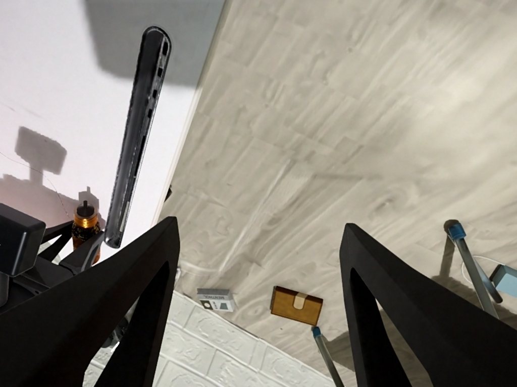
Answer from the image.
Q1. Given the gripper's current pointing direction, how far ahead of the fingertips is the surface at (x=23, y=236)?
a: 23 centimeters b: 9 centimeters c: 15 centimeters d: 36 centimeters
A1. b

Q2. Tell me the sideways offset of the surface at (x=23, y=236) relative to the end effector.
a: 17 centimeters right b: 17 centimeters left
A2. b

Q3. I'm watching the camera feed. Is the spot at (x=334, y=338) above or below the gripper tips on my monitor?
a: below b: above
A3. a

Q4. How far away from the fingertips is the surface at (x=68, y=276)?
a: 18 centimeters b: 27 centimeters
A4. b

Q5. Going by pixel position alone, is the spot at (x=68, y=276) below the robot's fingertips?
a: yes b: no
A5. a

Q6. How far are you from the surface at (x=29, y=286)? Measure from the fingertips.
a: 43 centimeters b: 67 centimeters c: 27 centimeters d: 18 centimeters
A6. c

